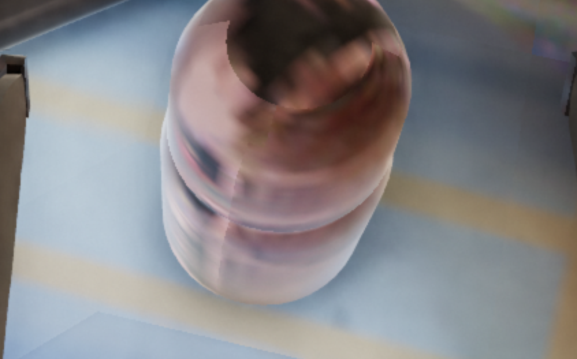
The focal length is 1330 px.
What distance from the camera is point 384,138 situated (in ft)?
0.35

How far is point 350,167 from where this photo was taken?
10.5 centimetres

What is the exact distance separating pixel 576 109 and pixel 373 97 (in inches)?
0.66

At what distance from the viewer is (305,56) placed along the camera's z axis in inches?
3.96

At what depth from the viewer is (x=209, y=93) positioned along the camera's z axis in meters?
0.10

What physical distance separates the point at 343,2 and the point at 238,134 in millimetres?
13

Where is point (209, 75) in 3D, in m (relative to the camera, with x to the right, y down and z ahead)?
(-0.006, -0.008, 0.102)

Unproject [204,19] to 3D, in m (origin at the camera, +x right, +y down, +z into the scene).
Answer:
(-0.007, -0.013, 0.105)

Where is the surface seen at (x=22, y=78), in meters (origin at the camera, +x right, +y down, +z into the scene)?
(-0.021, -0.008, 0.103)

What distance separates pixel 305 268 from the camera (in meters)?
0.12

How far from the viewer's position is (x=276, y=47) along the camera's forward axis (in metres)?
0.10

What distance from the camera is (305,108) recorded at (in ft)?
0.33

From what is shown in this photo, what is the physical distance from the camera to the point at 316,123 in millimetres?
101

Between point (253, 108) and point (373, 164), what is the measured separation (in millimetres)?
12

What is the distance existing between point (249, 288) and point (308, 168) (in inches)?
1.14

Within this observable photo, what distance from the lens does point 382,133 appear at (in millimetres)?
105
